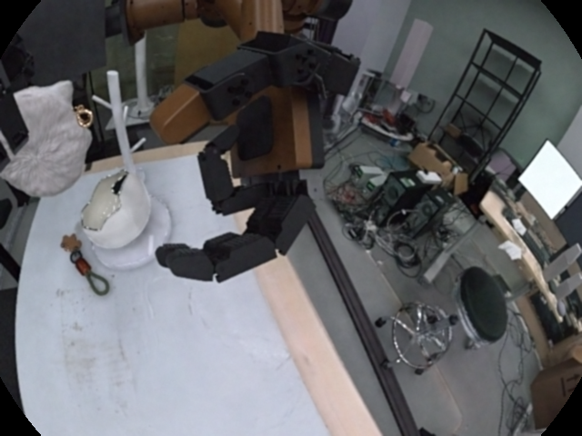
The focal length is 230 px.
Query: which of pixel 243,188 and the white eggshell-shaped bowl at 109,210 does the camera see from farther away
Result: The white eggshell-shaped bowl at 109,210
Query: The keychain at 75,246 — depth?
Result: Approximately 288 mm
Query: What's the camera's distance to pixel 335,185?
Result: Approximately 1609 mm
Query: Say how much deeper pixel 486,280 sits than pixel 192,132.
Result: Approximately 522 mm
